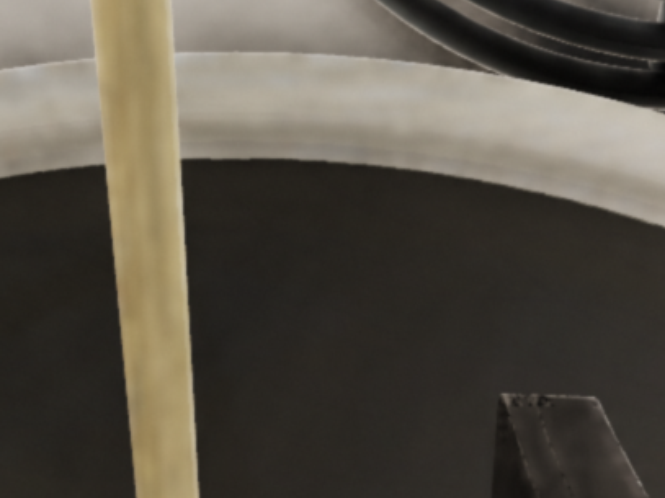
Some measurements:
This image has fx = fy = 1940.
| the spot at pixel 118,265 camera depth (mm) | 127 |
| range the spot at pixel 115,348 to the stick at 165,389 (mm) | 167 |
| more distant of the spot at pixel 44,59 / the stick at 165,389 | spot at pixel 44,59 |
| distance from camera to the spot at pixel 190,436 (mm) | 140 |
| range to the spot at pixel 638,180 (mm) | 299 |
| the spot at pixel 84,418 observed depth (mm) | 298 |
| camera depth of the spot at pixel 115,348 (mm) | 300 |
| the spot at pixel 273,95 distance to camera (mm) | 297 |
